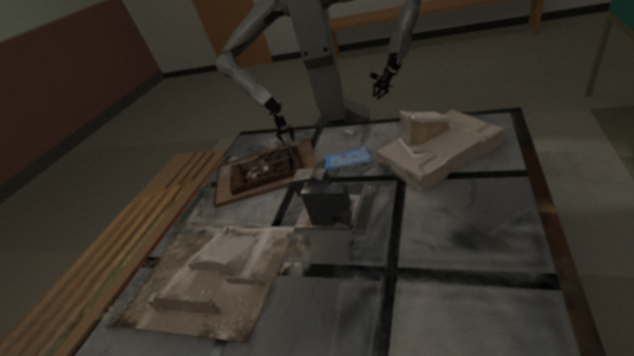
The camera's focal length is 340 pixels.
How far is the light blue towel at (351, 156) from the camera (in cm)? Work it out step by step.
Physical size: about 25.4 cm
Opposite edges: (325, 162), (369, 153)
Apparent size = sqrt((369 - 325)^2 + (162 - 153)^2) = 45 px
Depth = focal length * physical size / apparent size = 340 * 25.4 / 45 = 191.9 cm
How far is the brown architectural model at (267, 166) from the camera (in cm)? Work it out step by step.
Physical size: about 43.0 cm
Opposite edges: (230, 178), (299, 156)
Apparent size = sqrt((299 - 230)^2 + (178 - 156)^2) = 72 px
Depth = focal length * physical size / apparent size = 340 * 43.0 / 72 = 203.1 cm
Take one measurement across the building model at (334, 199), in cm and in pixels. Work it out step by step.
Physical size: about 37.0 cm
Opposite edges: (297, 196), (372, 203)
Apparent size = sqrt((372 - 297)^2 + (203 - 196)^2) = 75 px
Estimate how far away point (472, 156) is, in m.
1.725
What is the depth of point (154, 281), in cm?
157.8
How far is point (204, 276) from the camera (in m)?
1.530
